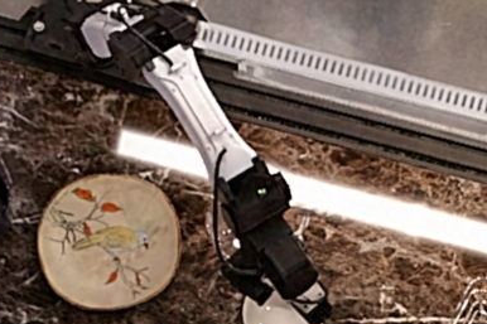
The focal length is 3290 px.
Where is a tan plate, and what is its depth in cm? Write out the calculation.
Pixel: (96, 216)
Edge pixels: (36, 242), (180, 242)
Size in pixels = 180 - 36 = 144 px
Physical size ~ 19.5 cm
Depth = focal length * physical size / size in pixels = 3290 * 19.5 / 144 = 445.5 cm
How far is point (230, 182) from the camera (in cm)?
410.0
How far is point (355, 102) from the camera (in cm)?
453.9
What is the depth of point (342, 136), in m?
4.538
